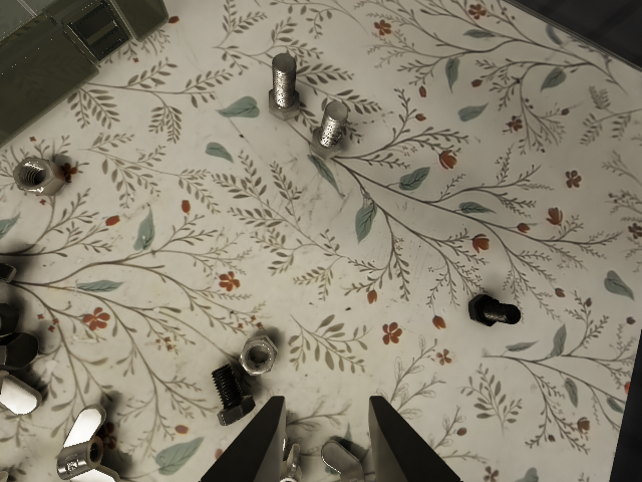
the camera and the silver nut at pixel <251, 343> less than 290 millimeters apart? Answer yes or no.
=> Yes.
Give me the depth of the silver screw at pixel <279, 103>. [mm]
=> 219
Between the black screw at pixel <223, 381> and the spot at <523, 59>, which is nearer the lens?
=> black screw at pixel <223, 381>
in the picture how much farther away the spot at <173, 5> is than the spot at <235, 395>
[mm]
=> 41
Which object lies further away from the lens, the silver fastener at pixel <80, 467> or the spot at <635, 97>?
=> spot at <635, 97>
